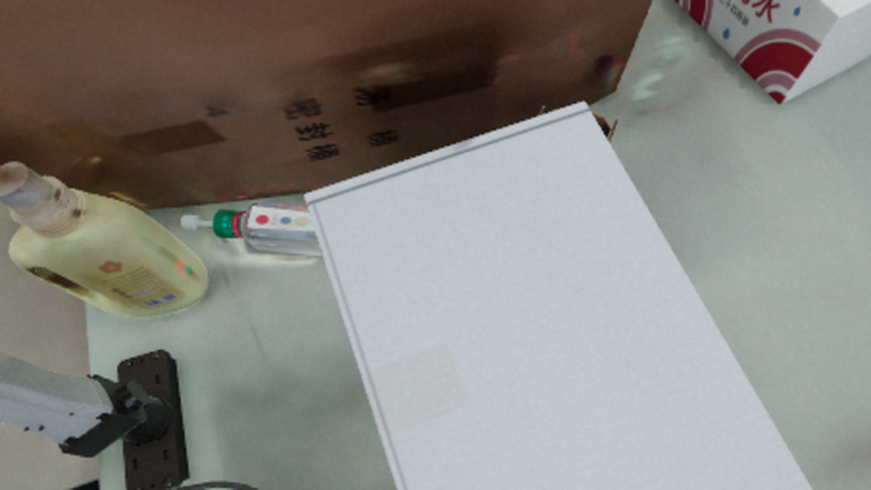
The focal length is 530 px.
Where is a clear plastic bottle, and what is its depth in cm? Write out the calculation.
Position in the image: (295, 227)
Edge pixels: (266, 251), (271, 202)
Apparent span = √((271 − 266)² + (251 − 202)²) = 49 px
True span ≈ 7.7 cm
Depth = focal length × true span / apparent span = 530 × 7.7 / 49 = 83.3 cm
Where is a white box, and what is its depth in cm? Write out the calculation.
Position in the image: (489, 358)
Edge pixels: (392, 473), (711, 317)
Apparent span = √((711 − 392)² + (473 − 317)²) = 355 px
True span ≈ 22.7 cm
Depth = focal length × true span / apparent span = 530 × 22.7 / 355 = 33.9 cm
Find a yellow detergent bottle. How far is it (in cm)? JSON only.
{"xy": [139, 269], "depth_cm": 69.1}
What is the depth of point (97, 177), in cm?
76.3
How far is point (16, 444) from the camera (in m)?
1.241
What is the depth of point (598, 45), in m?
0.779
